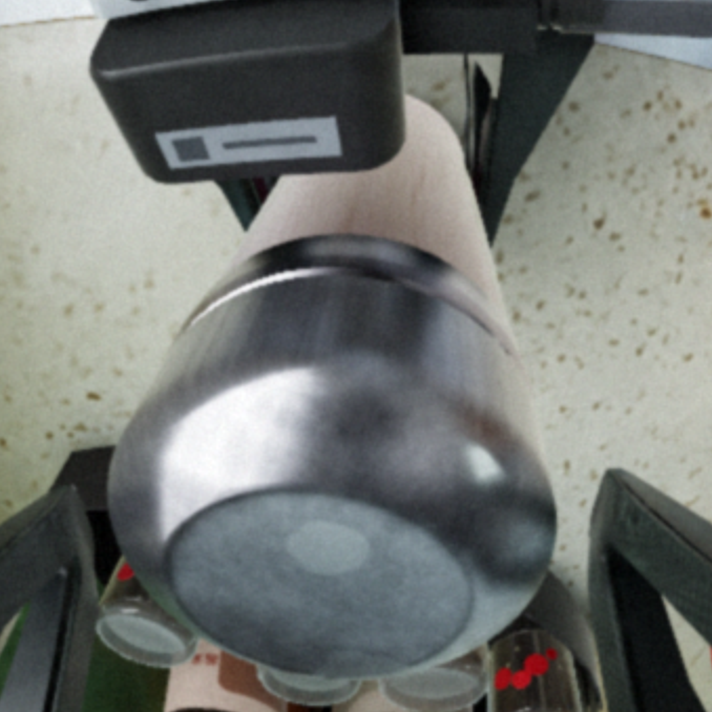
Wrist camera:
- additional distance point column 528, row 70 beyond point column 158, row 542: 5.8 centimeters.
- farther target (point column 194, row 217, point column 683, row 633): Point column 683, row 633.
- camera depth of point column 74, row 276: 27.0 centimeters.
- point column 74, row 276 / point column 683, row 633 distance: 43.1 centimeters.
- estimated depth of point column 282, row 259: 9.3 centimeters.
